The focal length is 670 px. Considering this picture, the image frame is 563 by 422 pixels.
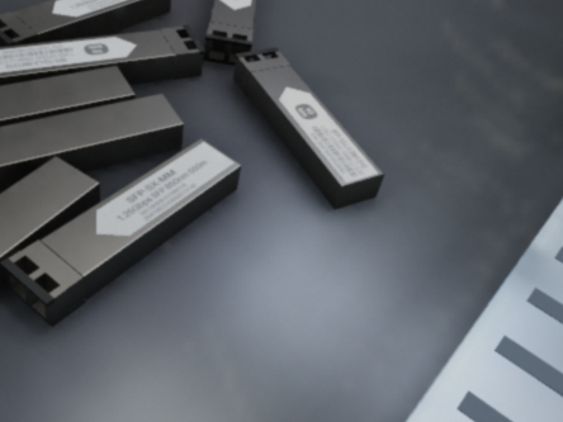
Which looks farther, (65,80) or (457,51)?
(457,51)

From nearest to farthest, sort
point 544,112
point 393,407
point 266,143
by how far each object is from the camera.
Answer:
point 393,407, point 266,143, point 544,112

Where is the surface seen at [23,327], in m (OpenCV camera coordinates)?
(-0.051, 0.023, 0.132)

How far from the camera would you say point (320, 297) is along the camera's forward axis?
5.90 inches

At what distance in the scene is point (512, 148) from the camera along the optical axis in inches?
7.89

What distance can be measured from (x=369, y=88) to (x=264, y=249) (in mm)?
77

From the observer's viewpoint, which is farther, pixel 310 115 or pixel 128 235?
pixel 310 115

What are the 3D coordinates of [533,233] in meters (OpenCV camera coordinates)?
(0.066, 0.006, 0.176)

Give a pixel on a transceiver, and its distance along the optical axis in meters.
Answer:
[346, 180], 0.165 meters

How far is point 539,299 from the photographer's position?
0.393 ft

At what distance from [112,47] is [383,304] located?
0.335 ft

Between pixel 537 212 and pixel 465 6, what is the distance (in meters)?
0.109

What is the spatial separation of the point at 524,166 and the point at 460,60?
0.053m

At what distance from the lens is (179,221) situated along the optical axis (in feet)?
0.498

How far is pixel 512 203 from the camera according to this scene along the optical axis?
7.21 inches

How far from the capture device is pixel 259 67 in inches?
7.53

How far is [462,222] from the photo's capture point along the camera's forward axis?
17.5 centimetres

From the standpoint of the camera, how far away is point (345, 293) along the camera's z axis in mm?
152
